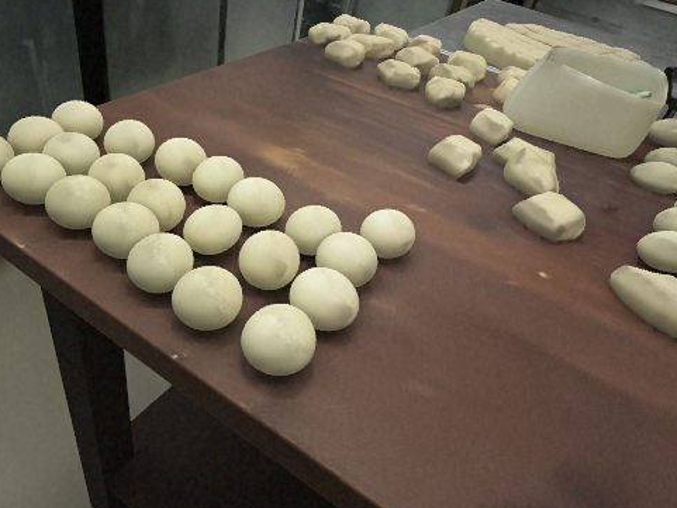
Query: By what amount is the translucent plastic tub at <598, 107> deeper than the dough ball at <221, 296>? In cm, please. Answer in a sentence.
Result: The depth of the translucent plastic tub at <598, 107> minus the depth of the dough ball at <221, 296> comes out to 40.6 centimetres.
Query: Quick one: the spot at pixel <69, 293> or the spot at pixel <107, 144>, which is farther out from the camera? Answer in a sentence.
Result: Depth comparison of the spot at pixel <107, 144> and the spot at pixel <69, 293>: the farther is the spot at pixel <107, 144>.
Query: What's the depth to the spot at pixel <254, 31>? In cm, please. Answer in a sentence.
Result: Along the camera's viewing axis, the spot at pixel <254, 31> is 203.0 centimetres out.
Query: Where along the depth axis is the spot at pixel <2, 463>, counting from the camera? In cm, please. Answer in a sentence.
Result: The spot at pixel <2, 463> lies at roughly 108.0 centimetres from the camera.
